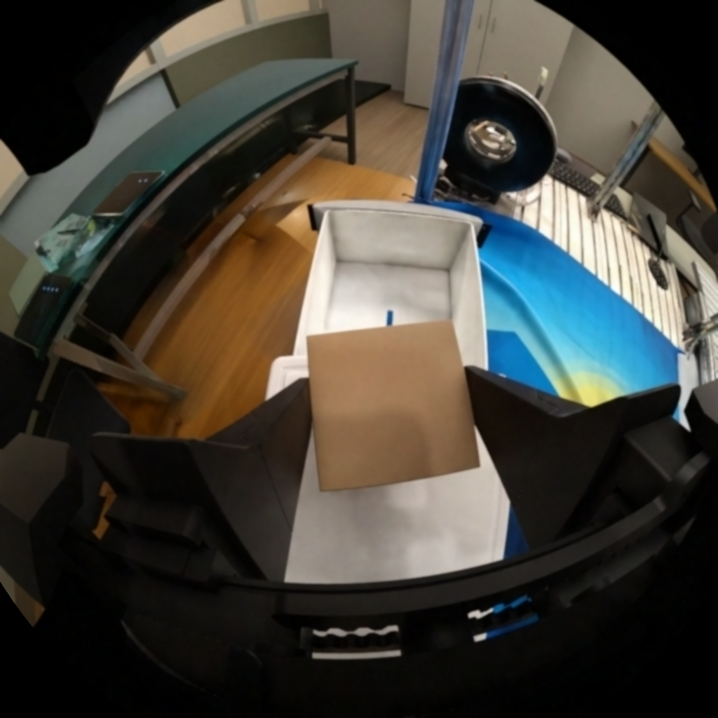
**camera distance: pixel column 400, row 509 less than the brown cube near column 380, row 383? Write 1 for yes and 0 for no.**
0

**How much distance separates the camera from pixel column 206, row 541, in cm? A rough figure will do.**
4 cm

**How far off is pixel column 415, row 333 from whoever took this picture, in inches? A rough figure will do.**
4 in

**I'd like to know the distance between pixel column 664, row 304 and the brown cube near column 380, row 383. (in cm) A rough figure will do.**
85 cm

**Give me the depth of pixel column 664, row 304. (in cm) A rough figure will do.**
44 cm

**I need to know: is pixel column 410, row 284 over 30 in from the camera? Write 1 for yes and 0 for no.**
0

